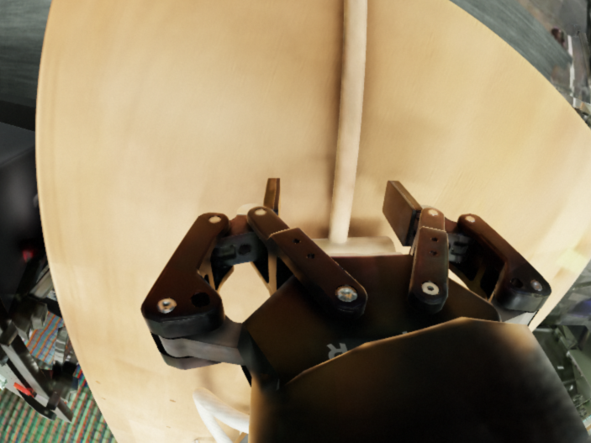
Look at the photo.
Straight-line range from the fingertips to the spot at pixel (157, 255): 5.5 inches.
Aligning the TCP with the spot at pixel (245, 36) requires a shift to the left.
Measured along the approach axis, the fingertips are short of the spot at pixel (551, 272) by 0.2 inches.
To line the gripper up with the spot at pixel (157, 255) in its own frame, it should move 4.9 inches to the left and 2.4 inches down.
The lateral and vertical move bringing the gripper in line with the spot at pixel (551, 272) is 10.9 inches to the right and 4.0 inches down.
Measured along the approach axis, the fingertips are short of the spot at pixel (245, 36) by 0.4 inches.
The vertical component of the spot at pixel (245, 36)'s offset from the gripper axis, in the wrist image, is 3.4 inches up.
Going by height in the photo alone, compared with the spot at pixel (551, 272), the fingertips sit higher.
